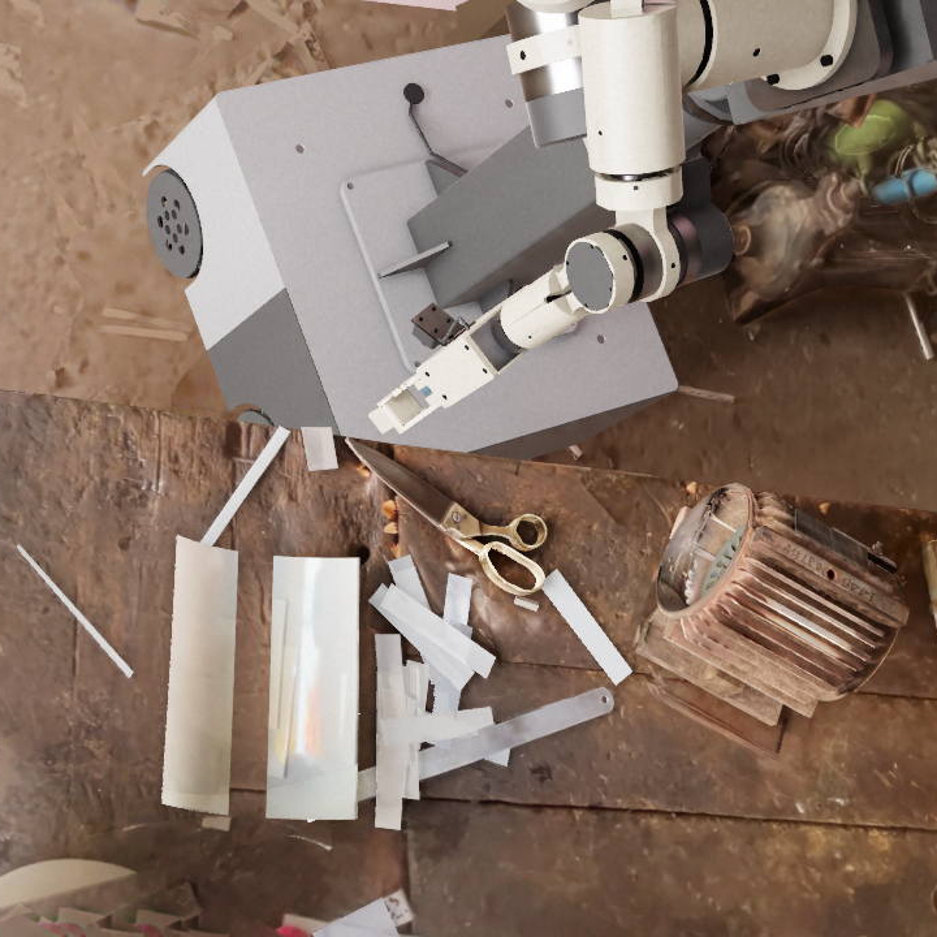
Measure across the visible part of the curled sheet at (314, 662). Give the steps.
Actual size ≈ 22.8 cm
Endpoints: (311, 819), (316, 558)
Size in the image = √((316 − 311)² + (819 − 558)²) = 261 px
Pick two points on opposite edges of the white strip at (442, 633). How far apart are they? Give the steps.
Actual size ≈ 11.7 cm
Endpoints: (386, 594), (490, 668)
Size in the image = √((490 − 386)² + (668 − 594)²) = 128 px
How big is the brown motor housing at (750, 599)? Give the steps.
Actual size ≈ 21.9 cm
Endpoints: (662, 559), (883, 660)
Size in the image = √((883 − 662)² + (660 − 559)²) = 243 px
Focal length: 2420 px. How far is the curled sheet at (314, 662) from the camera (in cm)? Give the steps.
Distance = focal length × actual size / size in the image = 2420 × 22.8 / 261 = 211.4 cm
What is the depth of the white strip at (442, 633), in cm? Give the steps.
Distance = focal length × actual size / size in the image = 2420 × 11.7 / 128 = 221.2 cm
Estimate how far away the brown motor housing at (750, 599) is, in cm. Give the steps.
Distance = focal length × actual size / size in the image = 2420 × 21.9 / 243 = 218.1 cm
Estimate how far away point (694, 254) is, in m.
1.777
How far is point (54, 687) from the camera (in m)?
1.985
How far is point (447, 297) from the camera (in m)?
2.917
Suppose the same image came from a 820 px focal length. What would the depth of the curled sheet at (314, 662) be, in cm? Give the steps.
Distance = focal length × actual size / size in the image = 820 × 22.8 / 261 = 71.6 cm
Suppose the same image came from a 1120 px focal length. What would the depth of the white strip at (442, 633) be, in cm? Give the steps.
Distance = focal length × actual size / size in the image = 1120 × 11.7 / 128 = 102.4 cm
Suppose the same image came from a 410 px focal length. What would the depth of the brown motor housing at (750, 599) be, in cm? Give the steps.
Distance = focal length × actual size / size in the image = 410 × 21.9 / 243 = 37.0 cm
